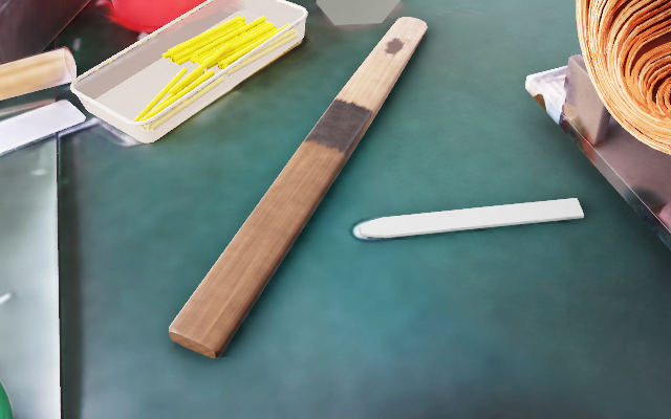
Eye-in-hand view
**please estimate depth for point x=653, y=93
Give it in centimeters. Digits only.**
28.6

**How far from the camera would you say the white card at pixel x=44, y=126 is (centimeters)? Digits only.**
43.4

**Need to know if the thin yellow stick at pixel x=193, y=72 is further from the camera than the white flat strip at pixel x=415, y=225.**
Yes

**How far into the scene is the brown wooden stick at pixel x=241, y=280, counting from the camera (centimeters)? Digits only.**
33.1

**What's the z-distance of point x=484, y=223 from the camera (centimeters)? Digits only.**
35.4

